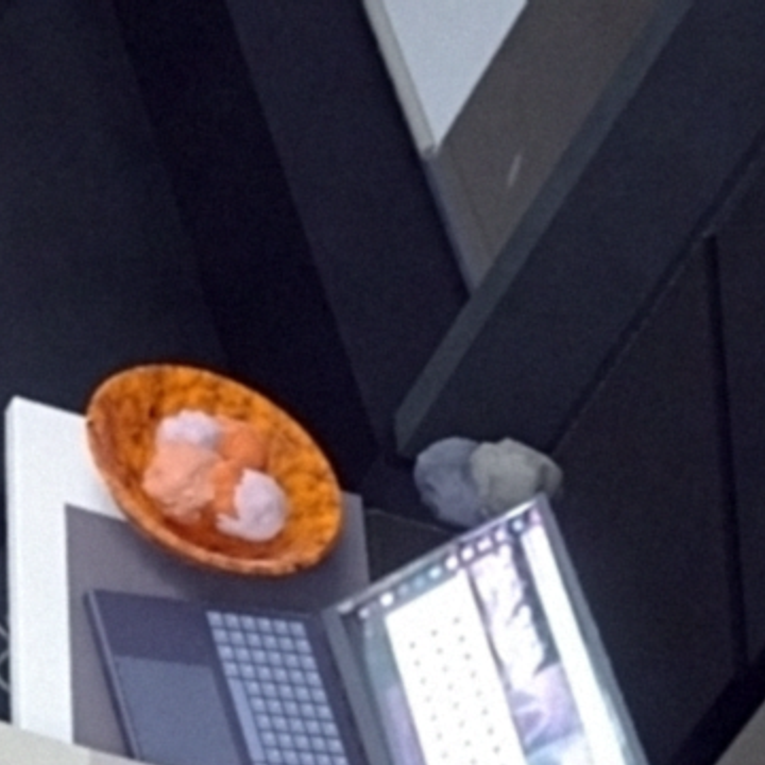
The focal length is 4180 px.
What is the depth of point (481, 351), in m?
4.47
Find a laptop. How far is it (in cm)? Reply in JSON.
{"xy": [474, 634], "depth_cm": 358.2}
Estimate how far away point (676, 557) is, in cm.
391.5
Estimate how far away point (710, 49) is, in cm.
418.0
